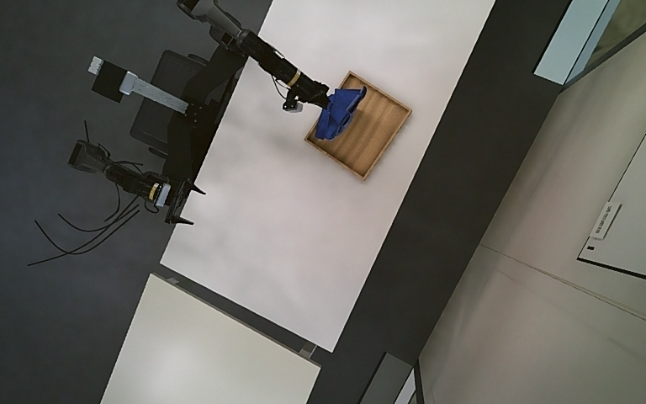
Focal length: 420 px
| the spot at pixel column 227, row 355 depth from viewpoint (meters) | 1.56 |
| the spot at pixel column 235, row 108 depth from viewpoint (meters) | 1.57 |
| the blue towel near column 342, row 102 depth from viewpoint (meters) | 1.31 |
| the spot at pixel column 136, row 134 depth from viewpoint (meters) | 2.17 |
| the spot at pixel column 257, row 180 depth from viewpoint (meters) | 1.55 |
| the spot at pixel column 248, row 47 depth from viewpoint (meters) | 1.15 |
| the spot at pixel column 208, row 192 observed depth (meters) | 1.59 |
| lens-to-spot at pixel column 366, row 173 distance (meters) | 1.46 |
